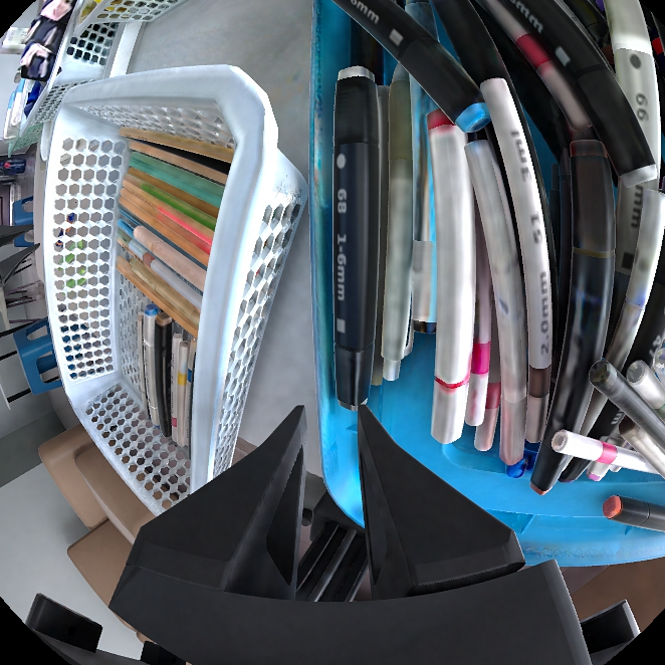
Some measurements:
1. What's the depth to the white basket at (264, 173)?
~0.067 m.
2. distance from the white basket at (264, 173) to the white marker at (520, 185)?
~0.073 m.
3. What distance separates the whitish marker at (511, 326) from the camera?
~0.095 m.
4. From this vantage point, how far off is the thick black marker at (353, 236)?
~0.110 m.
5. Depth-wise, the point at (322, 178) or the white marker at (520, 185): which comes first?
The white marker at (520, 185).
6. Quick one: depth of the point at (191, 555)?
~0.034 m.
